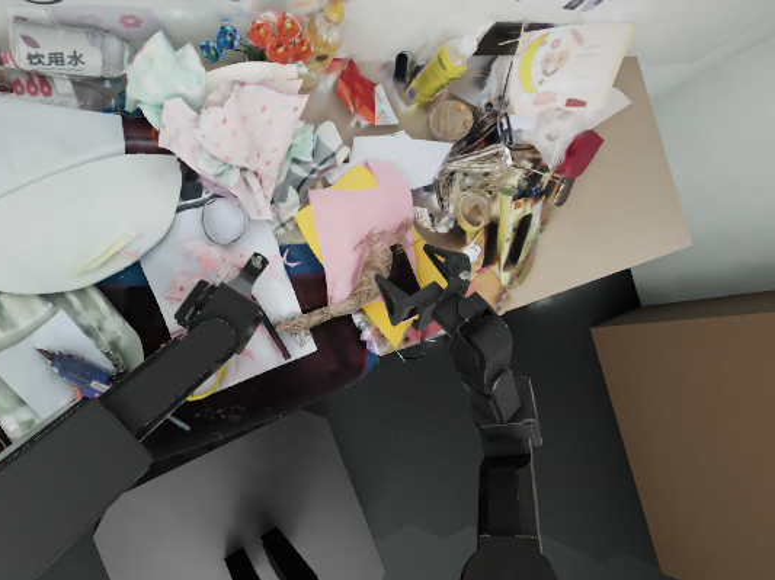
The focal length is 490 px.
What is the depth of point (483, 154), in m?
1.122
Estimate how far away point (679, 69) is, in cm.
182.4
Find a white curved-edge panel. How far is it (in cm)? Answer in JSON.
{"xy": [80, 208], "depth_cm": 71.2}
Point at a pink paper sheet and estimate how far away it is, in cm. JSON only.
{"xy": [348, 218], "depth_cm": 91.8}
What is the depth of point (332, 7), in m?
0.775
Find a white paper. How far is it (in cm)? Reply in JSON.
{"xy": [55, 335], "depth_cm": 66.1}
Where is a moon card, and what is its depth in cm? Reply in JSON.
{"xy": [540, 55], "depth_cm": 112.3}
